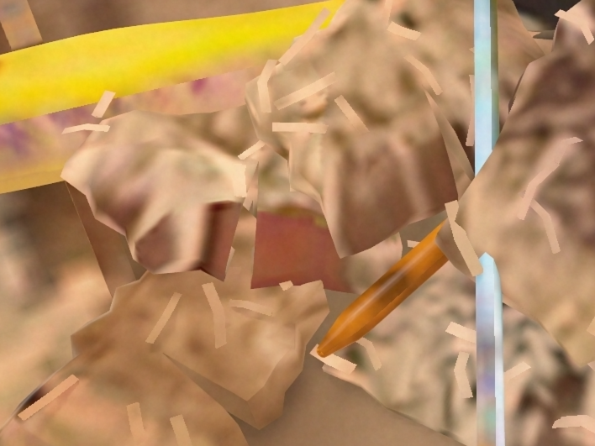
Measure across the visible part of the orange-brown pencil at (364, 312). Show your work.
Physical size ≈ 3.8 cm
Endpoints: (318, 355), (438, 247)
Size in the image = √((438 − 318)² + (355 − 247)²) = 161 px
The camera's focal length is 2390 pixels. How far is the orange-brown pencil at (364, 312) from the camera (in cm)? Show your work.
Distance = focal length × physical size ÷ size in the image = 2390 × 3.8 ÷ 161 = 56.4 cm
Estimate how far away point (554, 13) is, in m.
0.602
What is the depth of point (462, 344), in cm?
56.4
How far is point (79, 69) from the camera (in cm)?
59.1
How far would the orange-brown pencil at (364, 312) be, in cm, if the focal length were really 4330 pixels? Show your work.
Distance = focal length × physical size ÷ size in the image = 4330 × 3.8 ÷ 161 = 102.2 cm
